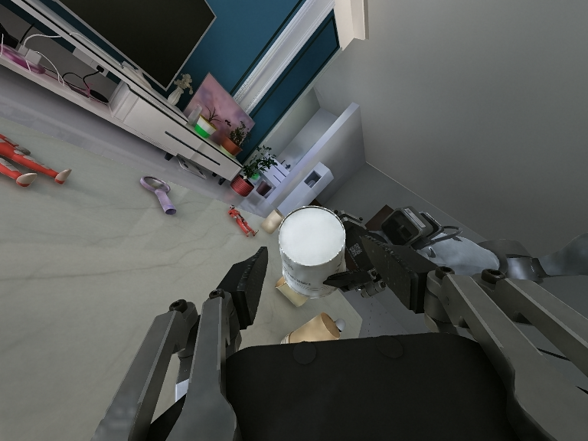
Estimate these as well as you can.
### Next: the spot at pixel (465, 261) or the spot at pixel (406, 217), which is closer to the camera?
The spot at pixel (406, 217) is nearer the lens.

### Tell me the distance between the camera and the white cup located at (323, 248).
Maybe 131 mm.

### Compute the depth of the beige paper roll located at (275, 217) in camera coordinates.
801 mm or so.

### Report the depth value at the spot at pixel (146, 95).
I'd say 1337 mm.

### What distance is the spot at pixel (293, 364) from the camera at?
I'd say 40 mm.

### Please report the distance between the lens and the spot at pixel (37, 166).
Maybe 255 mm.

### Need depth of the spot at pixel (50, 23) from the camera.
Around 938 mm.

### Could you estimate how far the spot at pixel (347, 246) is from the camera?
230 mm.

